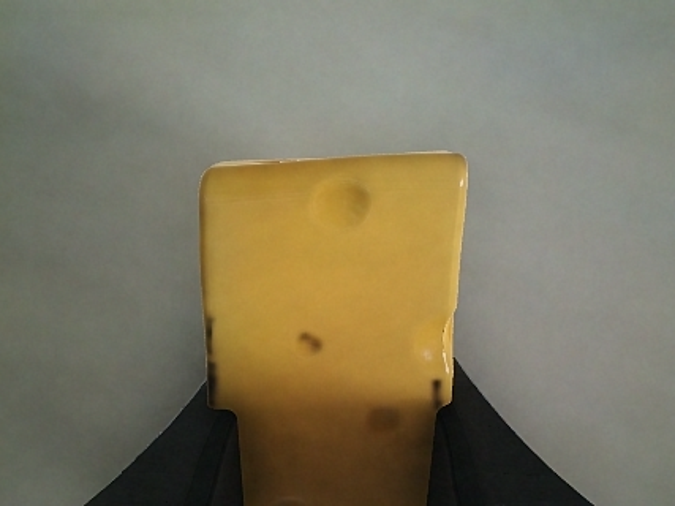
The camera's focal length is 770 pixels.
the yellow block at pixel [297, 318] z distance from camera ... 9.7 cm.
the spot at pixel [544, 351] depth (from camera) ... 14.8 cm.
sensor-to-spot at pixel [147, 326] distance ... 14.9 cm.
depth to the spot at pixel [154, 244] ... 15.4 cm.
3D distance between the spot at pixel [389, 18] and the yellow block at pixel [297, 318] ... 9.8 cm.
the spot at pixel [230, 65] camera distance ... 16.8 cm.
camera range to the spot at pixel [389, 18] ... 17.3 cm.
